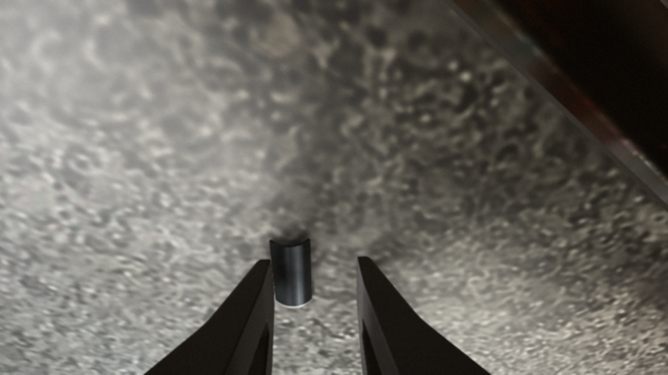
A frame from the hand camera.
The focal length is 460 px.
Sideways adjustment for the spot at x=629, y=279?
=> 87 millimetres right, roughly.
Measure the sideways offset of the spot at x=86, y=317 from the jaws.
=> 65 millimetres left or so.
How far is the spot at x=86, y=317 from where the picture was taken?
=> Looks like 132 millimetres.
